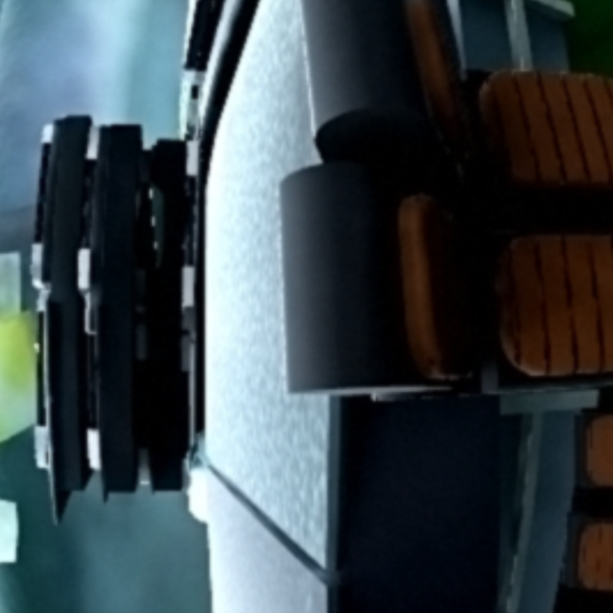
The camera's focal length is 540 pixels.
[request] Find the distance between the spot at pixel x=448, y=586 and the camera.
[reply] about 11 centimetres
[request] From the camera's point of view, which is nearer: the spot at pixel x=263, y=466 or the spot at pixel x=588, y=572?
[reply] the spot at pixel x=588, y=572
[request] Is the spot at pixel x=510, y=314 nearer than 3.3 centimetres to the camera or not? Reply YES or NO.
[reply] NO
